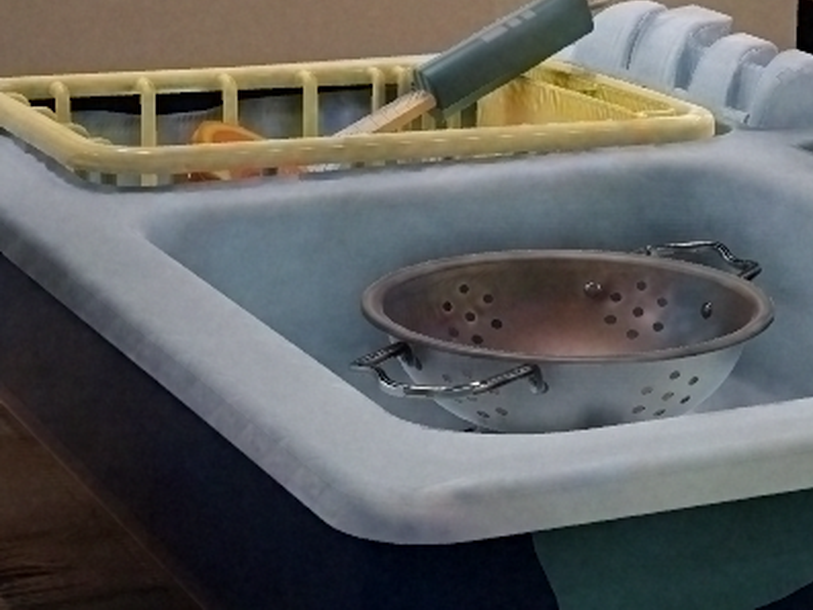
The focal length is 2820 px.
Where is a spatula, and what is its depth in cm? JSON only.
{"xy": [461, 68], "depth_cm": 83.8}
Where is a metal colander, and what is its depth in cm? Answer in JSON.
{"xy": [537, 299], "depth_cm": 73.3}
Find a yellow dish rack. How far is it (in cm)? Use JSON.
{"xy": [555, 89], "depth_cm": 82.8}
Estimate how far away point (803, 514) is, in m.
0.55
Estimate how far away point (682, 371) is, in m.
0.66
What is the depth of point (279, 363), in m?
0.57
